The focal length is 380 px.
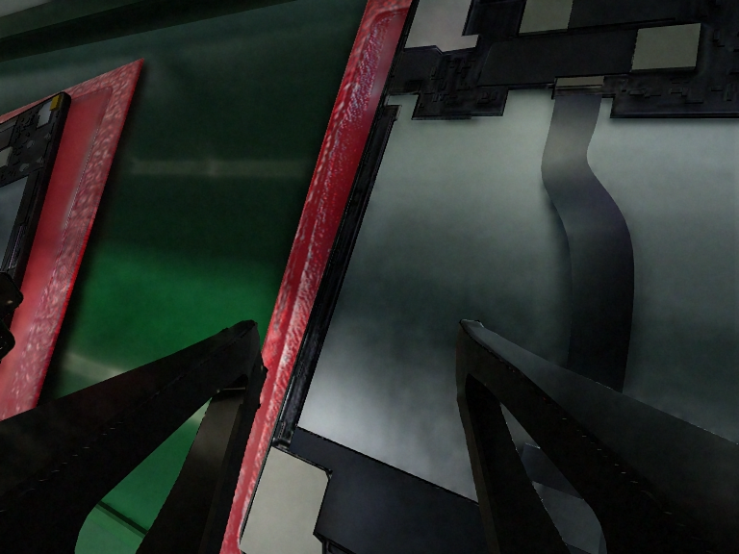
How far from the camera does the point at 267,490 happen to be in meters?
0.136

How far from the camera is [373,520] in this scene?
0.395 feet

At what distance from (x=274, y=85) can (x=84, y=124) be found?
165 millimetres

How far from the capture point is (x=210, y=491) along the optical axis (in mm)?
73

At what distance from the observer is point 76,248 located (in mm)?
236

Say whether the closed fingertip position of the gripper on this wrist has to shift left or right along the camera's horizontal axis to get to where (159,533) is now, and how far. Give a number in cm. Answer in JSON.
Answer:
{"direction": "left", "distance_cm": 3.5}

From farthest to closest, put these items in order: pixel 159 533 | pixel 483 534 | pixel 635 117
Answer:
pixel 635 117 > pixel 483 534 > pixel 159 533

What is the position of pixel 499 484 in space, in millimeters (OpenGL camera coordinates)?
(25, -40, -74)

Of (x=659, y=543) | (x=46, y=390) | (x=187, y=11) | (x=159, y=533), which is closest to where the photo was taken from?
(x=659, y=543)

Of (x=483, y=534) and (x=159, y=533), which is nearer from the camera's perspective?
(x=159, y=533)

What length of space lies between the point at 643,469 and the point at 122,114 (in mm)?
330

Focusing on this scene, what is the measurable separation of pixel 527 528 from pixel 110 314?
23.0cm

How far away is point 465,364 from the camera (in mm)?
86

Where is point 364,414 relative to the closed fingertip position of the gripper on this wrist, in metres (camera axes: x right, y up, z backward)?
(0.001, -0.031, -0.036)

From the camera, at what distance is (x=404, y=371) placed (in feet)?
0.436

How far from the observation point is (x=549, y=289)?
123 millimetres

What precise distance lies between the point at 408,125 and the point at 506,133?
4.1 cm

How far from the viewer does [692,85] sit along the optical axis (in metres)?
0.125

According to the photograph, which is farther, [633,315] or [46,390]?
[46,390]

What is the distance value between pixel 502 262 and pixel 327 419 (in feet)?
0.273

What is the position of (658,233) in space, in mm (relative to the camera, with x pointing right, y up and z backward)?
(88, 13, -117)

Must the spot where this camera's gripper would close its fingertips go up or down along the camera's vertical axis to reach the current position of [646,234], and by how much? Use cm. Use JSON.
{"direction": "up", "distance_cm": 3.0}

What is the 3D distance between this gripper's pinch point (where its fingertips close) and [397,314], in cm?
4.5

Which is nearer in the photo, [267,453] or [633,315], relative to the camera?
[633,315]

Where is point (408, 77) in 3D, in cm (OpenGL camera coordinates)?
(1.7, 8.9, -17.1)

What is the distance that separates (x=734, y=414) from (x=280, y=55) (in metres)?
0.257

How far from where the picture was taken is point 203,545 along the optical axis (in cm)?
6.7
